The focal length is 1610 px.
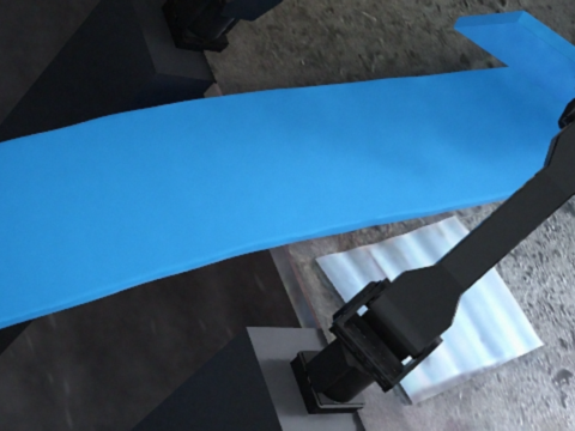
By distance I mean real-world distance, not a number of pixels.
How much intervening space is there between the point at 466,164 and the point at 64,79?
19.72 inches

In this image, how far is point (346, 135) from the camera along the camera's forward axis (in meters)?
1.869

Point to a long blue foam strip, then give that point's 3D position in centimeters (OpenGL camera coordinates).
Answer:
(20, 205), at (-26.1, 1.0, -157.9)

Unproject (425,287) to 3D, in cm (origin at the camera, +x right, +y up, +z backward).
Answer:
(13.3, -7.0, -155.4)

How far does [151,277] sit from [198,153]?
0.559 ft

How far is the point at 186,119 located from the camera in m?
1.726

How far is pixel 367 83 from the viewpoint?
77.00 inches

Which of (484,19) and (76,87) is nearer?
(76,87)

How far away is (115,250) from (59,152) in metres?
0.121

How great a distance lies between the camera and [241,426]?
161.4 centimetres

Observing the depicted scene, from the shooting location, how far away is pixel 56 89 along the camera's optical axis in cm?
191.1

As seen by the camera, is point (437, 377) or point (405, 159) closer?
point (437, 377)

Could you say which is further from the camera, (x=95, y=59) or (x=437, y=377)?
(x=95, y=59)

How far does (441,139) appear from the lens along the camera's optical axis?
1.984 meters

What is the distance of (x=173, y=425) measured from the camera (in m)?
1.699

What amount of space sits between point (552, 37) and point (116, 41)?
1.726 ft

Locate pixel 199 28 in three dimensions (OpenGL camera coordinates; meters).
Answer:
(-0.098, 0.209, -1.797)

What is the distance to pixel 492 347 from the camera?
182.8cm
